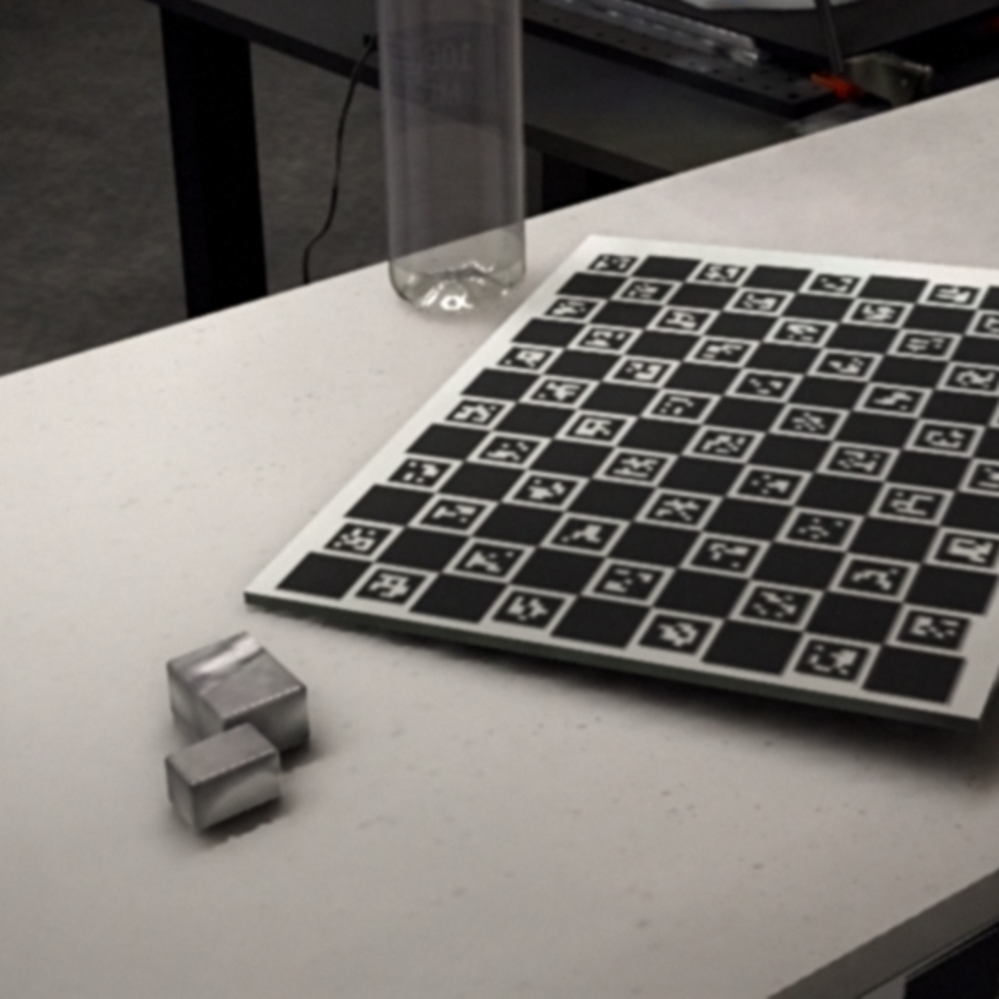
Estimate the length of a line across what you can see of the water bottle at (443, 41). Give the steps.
Actual size ≈ 7.1 cm
Opposite edges: (377, 43), (522, 39)
Apparent size = √((522 - 377)² + (43 - 39)²) = 145 px
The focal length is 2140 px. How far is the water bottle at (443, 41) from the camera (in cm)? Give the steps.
Depth = focal length · actual size / apparent size = 2140 · 7.1 / 145 = 104.8 cm
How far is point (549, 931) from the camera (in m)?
0.688
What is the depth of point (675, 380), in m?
1.003
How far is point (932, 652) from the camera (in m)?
0.779
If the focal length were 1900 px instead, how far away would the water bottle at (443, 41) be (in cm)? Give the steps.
Depth = focal length · actual size / apparent size = 1900 · 7.1 / 145 = 93.0 cm
